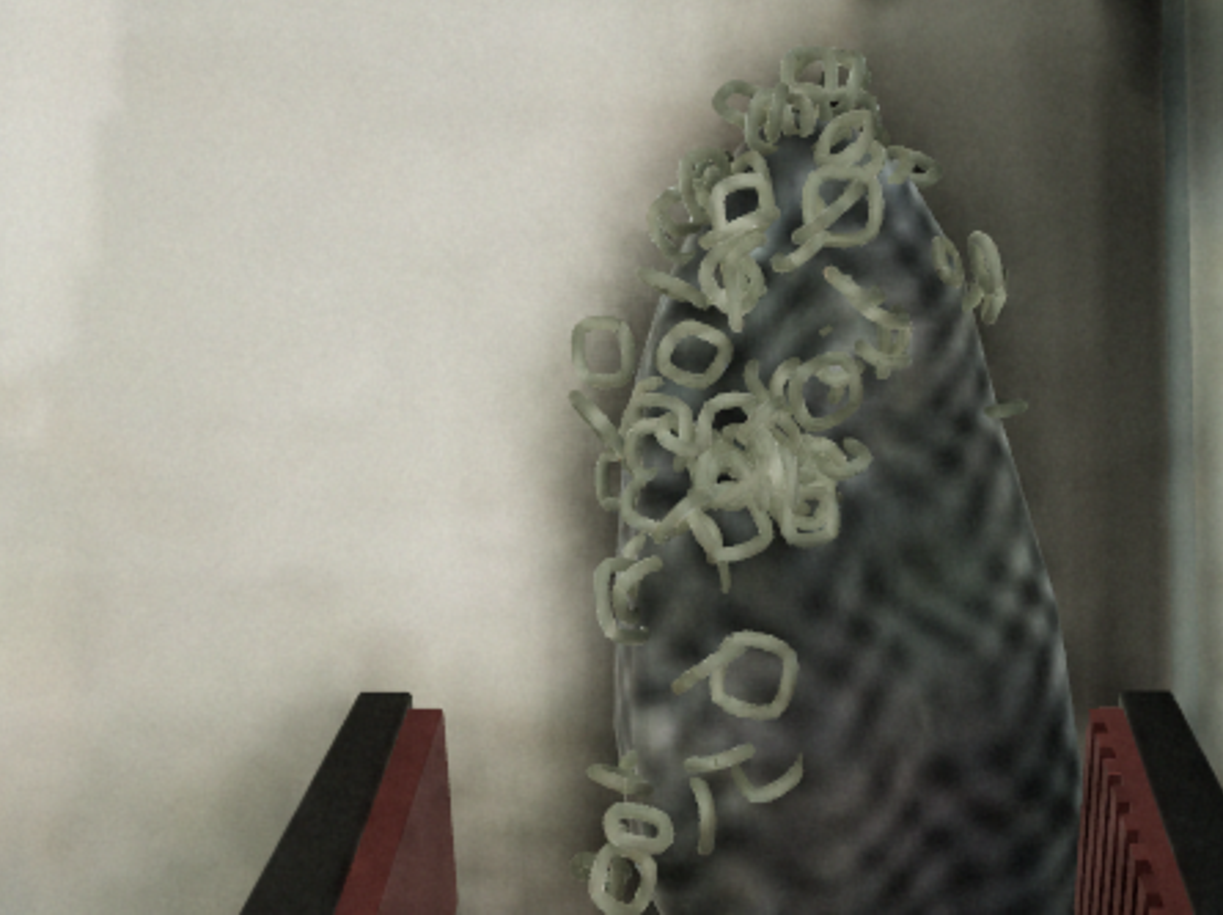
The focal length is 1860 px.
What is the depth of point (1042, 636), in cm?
18.9
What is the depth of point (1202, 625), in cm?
22.4
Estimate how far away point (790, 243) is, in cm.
18.6
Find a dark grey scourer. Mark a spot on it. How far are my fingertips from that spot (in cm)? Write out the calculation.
Where the fingertips would meet: pixel (765, 793), depth ≈ 17.0 cm
Dark grey scourer: pixel (825, 616), depth ≈ 18.1 cm
Forward = object depth - fingertip depth = 18.1 - 17.0 = 1.1 cm
Right of the fingertips ≈ 0.6 cm
Down from the fingertips ≈ -1.5 cm
Straight-line distance = √(forward² + right² + down²) = √(1.1² + 0.6² + (-1.5)²) = 2.0 cm
